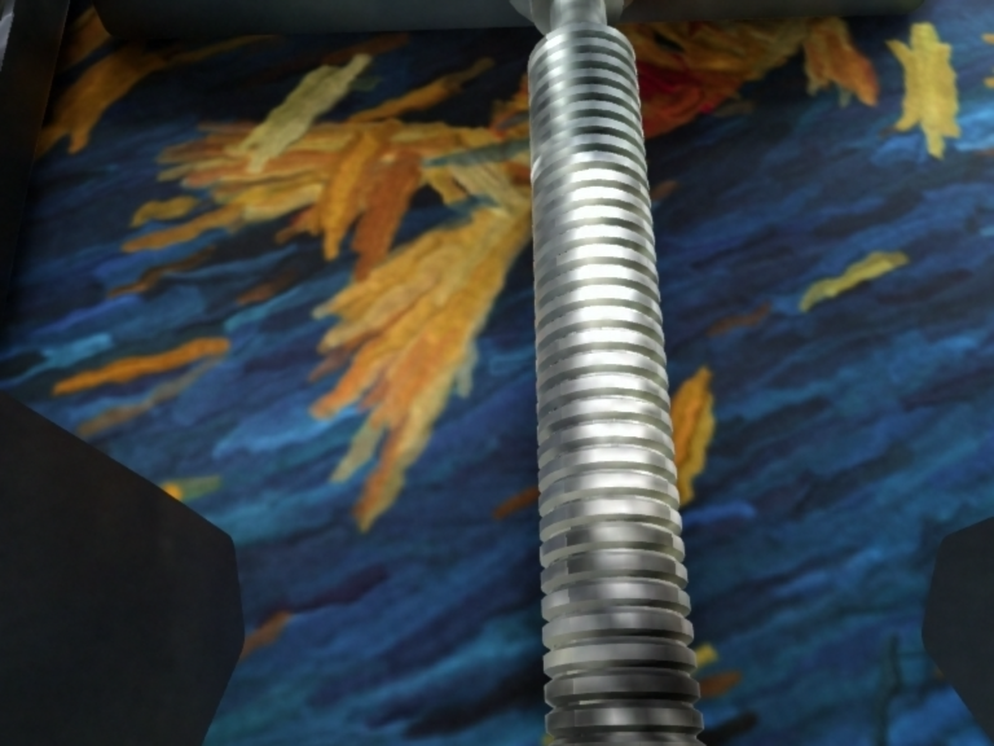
Hand cam up/down from the gripper axis for the spot at pixel column 876, row 290 ... Up
the spot at pixel column 876, row 290 left-right offset relative to the gripper ... Right by 0.051 m
the spot at pixel column 146, row 395 offset from gripper (L/R) ... Left by 0.058 m
fingers-to-spot at pixel column 654, row 22 vertical offset, gripper frame ... Up by 0.052 m
